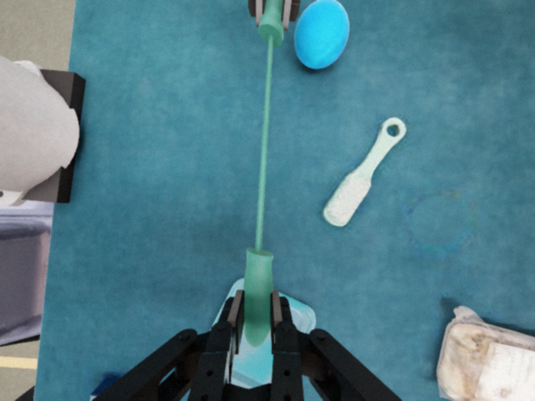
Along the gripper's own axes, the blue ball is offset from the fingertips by six centimetres right, twenty-five centimetres up and nine centimetres forward.
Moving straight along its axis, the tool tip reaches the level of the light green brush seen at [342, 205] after nine centimetres.
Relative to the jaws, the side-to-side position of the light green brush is ten centimetres right.
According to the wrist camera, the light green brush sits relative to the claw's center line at seven centimetres up.
